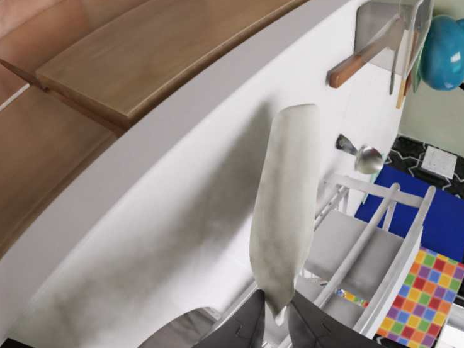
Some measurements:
How distant is the clear plastic tray located at (381,33) from the gripper fingertips, in millimeters? Tell me briefly. -> About 240mm.
In end-effector terms, how much left/right and up/down until the tool tip points at the wooden utensil located at (354,65), in millimeters? Tell me briefly. -> You'd go 79mm right and 120mm up.
Along the gripper's forward direction, how far do the fingertips have left to the silver wire dish rack located at (337,179), in millimeters? Tell me briefly. -> 204mm more.
What's the distance from my viewpoint to the large metal spoon located at (368,160), in millimeters? Tell me briefly. -> About 509mm from the camera.
